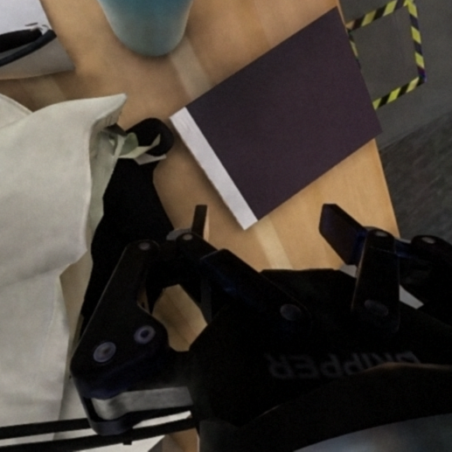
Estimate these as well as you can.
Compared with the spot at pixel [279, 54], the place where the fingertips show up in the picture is lower.
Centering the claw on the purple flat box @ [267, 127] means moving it 3 cm to the right and 4 cm up.
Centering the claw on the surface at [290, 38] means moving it 5 cm to the right and 13 cm up.
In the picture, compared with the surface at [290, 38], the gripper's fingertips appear lower.
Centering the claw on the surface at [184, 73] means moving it 6 cm to the left and 9 cm up.
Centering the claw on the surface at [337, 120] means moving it 11 cm to the right and 5 cm up.
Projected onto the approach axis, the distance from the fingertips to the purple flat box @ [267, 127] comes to 12 cm.
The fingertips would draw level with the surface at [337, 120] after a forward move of 14 cm.
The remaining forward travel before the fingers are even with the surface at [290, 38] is 14 cm.
